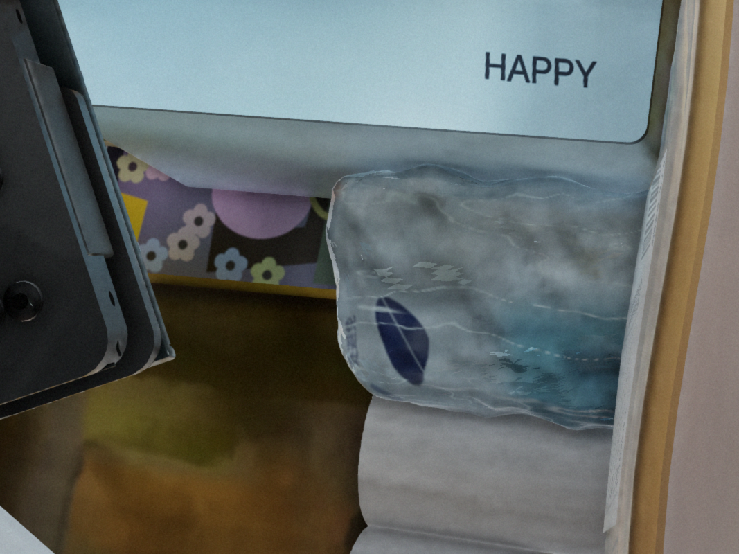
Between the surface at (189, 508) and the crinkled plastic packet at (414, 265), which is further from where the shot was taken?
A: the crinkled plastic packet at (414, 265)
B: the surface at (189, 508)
B: the surface at (189, 508)
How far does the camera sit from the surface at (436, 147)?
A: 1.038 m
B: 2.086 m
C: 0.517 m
C: 0.517 m
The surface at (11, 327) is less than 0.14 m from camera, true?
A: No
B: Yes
A: No
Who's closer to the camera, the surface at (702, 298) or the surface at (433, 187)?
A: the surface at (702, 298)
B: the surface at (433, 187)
A: the surface at (702, 298)
